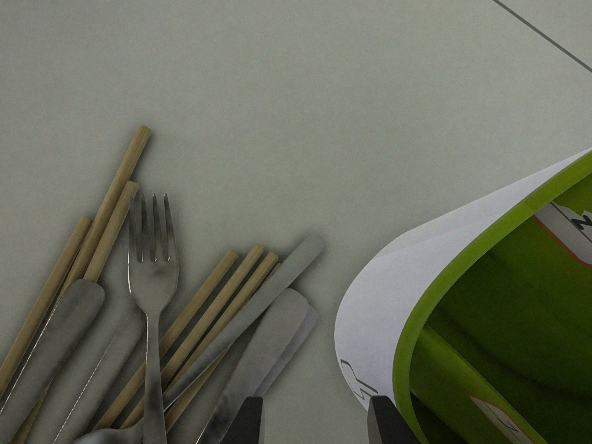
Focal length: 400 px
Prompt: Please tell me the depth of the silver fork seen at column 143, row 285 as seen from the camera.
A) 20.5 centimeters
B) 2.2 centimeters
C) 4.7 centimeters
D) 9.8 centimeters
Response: A

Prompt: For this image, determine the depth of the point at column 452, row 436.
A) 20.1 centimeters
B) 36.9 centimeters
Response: A

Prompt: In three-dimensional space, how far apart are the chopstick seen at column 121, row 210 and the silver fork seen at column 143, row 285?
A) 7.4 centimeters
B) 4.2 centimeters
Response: B

